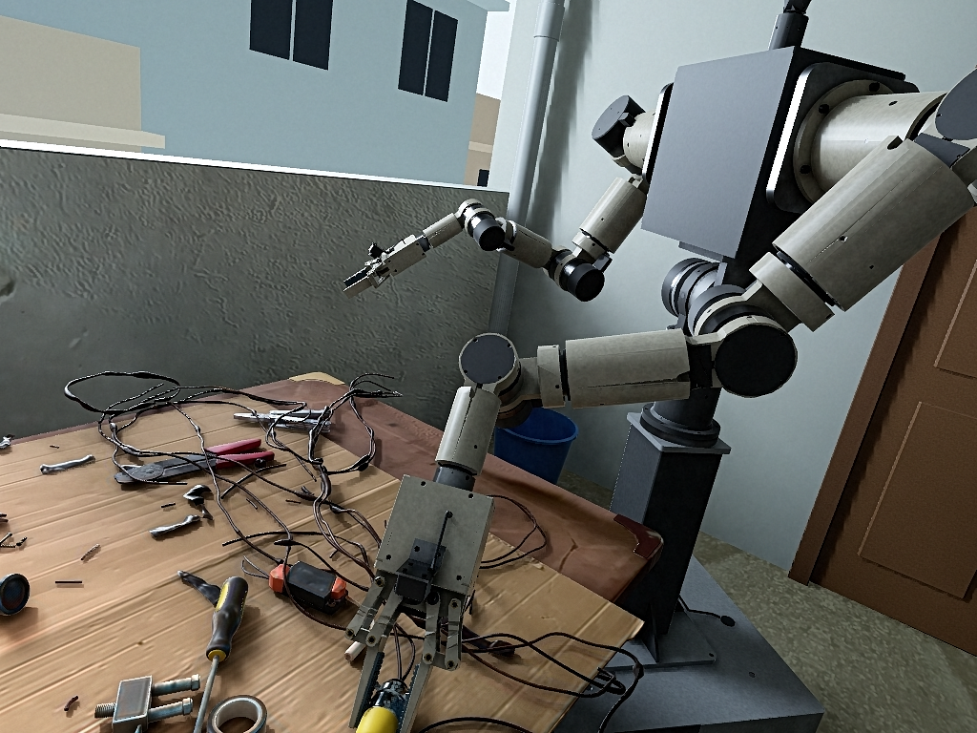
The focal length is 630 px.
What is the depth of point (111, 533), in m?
0.672
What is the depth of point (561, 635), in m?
0.623
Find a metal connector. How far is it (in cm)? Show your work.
Location: (132, 692)
Endpoints: (146, 676), (147, 723)
Apparent size = sqrt((147 - 146)^2 + (723 - 676)^2) = 47 px
Real size: about 3.6 cm
Depth = focal length * real size / apparent size = 630 * 3.6 / 47 = 48.3 cm
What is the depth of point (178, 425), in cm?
92.2
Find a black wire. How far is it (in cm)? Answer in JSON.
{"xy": [636, 666], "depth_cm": 59.4}
